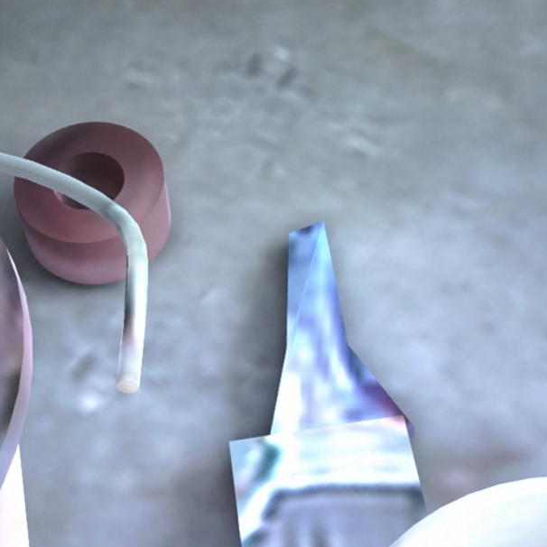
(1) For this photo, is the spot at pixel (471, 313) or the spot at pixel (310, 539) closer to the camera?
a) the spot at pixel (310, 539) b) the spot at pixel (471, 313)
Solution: a
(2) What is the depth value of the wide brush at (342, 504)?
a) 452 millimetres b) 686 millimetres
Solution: b
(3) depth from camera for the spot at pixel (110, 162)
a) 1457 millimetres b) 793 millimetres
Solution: b
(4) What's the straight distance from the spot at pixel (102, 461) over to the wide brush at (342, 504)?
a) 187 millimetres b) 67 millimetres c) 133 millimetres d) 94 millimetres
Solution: c
